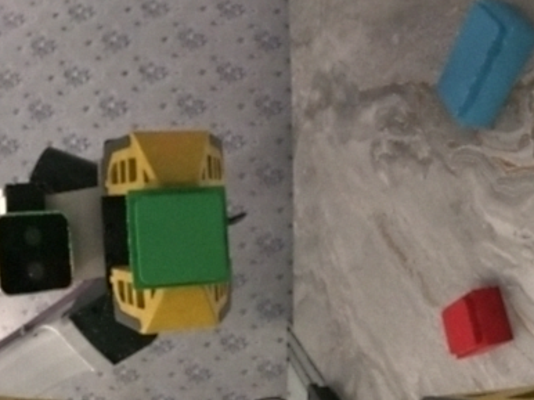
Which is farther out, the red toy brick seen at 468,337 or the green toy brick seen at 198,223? Between the red toy brick seen at 468,337 and the green toy brick seen at 198,223, the one lying at greater depth is the red toy brick.
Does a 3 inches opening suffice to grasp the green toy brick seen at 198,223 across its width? Yes
